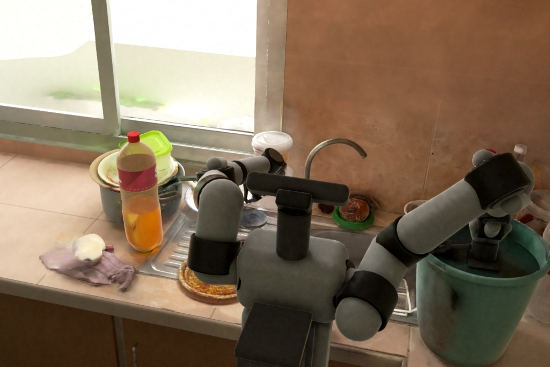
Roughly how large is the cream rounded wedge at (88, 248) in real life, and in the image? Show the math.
Real size ≈ 9.4 cm
Opposite edges: (72, 252), (105, 245)
Size in pixels = √((105 − 72)² + (252 − 245)²) = 34 px
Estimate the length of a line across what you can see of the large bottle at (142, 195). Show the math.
Real size ≈ 10.0 cm
Opposite edges: (121, 198), (158, 194)
Size in pixels = √((158 − 121)² + (198 − 194)²) = 37 px
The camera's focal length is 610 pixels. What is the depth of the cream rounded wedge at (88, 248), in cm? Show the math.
Depth = focal length × real size / size in pixels = 610 × 9.4 / 34 = 168.6 cm
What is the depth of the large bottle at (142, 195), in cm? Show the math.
Depth = focal length × real size / size in pixels = 610 × 10.0 / 37 = 164.9 cm
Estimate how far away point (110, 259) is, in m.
1.71
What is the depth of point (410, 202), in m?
1.93
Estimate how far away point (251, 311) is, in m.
1.09
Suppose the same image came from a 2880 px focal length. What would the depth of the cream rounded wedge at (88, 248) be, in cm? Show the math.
Depth = focal length × real size / size in pixels = 2880 × 9.4 / 34 = 796.2 cm
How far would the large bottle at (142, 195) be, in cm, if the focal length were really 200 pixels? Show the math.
Depth = focal length × real size / size in pixels = 200 × 10.0 / 37 = 54.1 cm
